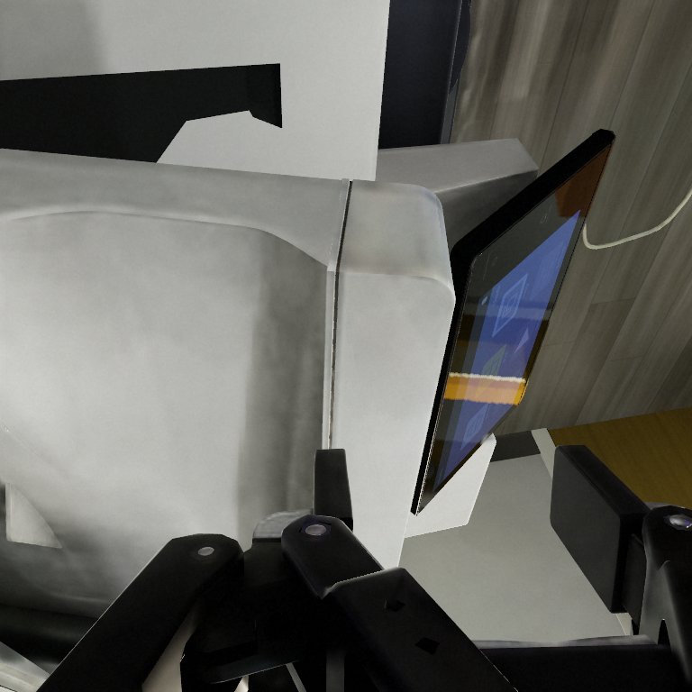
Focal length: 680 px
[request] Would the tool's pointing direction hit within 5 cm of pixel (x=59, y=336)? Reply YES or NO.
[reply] NO.
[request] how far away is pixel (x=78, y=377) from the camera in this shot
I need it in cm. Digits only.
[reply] 22.5
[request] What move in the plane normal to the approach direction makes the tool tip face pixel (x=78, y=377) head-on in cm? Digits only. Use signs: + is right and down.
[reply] [-11.0, -0.8]
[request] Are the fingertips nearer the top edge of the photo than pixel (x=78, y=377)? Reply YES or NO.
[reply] NO.
